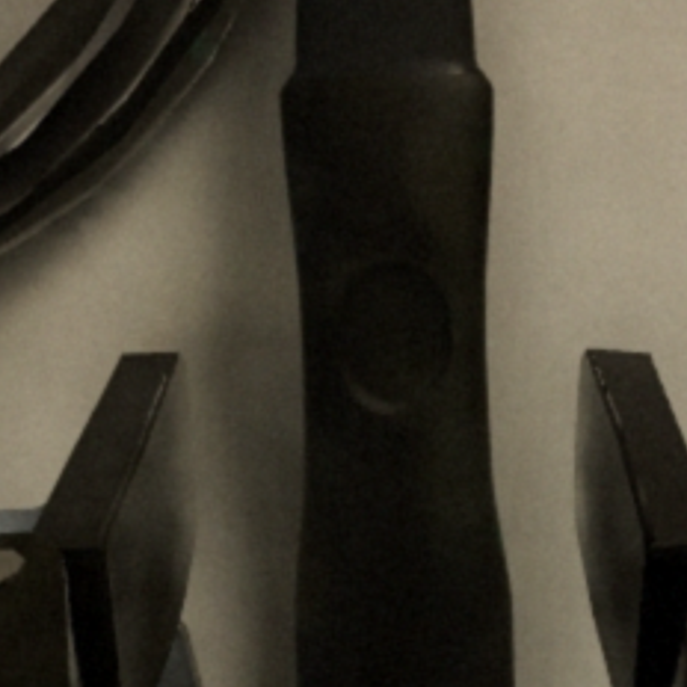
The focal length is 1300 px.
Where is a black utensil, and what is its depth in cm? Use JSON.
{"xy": [353, 155], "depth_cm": 14.2}
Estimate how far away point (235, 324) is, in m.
0.179
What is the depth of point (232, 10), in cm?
16.8
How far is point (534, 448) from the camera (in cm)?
18.2
